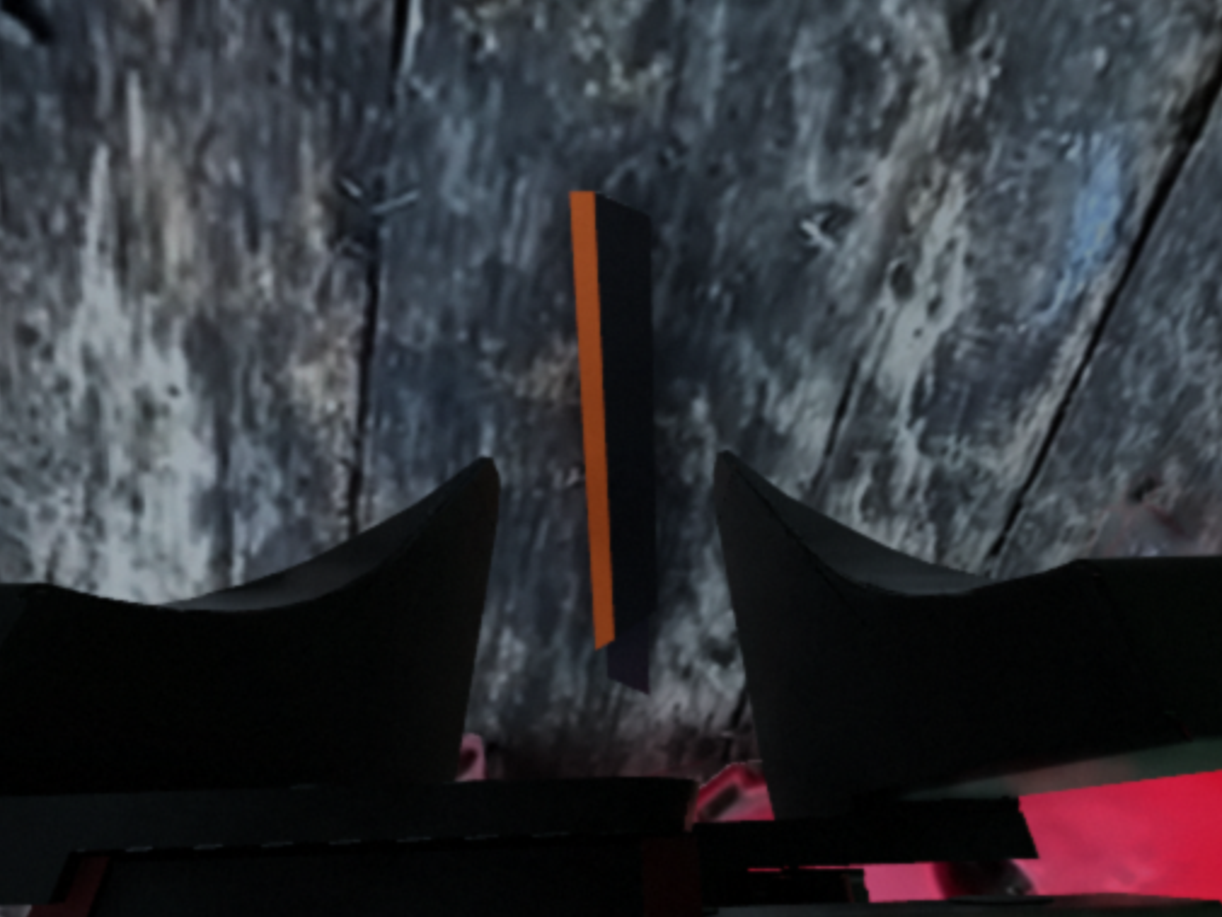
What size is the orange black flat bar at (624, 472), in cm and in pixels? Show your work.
Real span ~ 15.1 cm
Edge pixels: (609, 196), (637, 688)
Apparent span = sqrt((637 - 609)**2 + (688 - 196)**2) = 493 px
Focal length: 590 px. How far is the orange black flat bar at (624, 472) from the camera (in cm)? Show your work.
Depth = focal length * real span / apparent span = 590 * 15.1 / 493 = 18.1 cm
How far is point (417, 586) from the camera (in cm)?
9.6
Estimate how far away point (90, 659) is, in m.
0.039
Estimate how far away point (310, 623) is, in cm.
6.6
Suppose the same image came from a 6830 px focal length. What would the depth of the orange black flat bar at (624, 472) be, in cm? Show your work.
Depth = focal length * real span / apparent span = 6830 * 15.1 / 493 = 209.2 cm
